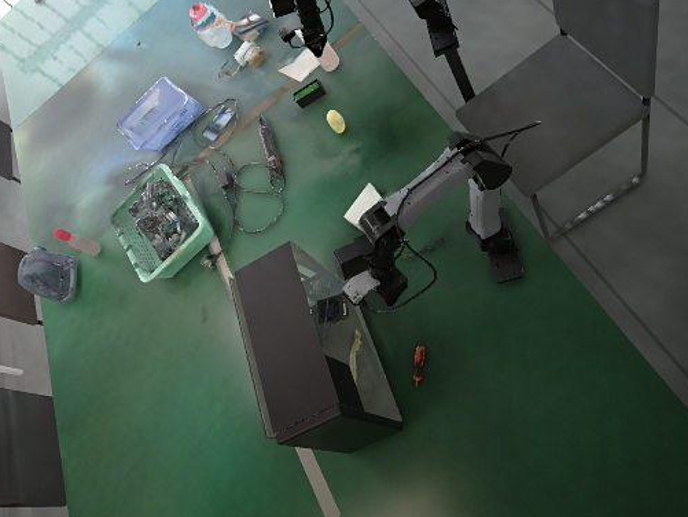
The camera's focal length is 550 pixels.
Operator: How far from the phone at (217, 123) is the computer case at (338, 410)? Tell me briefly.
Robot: It's about 1.36 m.
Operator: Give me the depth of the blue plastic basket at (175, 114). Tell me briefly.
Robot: Looks like 2.07 m.
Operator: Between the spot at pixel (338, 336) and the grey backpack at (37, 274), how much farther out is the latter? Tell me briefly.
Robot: 0.41 m more distance.
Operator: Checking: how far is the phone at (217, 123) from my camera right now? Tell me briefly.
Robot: It's 2.08 m away.
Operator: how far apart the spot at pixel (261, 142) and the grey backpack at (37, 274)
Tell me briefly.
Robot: Looks like 0.92 m.
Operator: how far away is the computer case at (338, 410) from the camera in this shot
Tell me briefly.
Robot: Somewhere near 1.09 m.
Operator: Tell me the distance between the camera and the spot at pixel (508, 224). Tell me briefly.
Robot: Its depth is about 1.43 m.
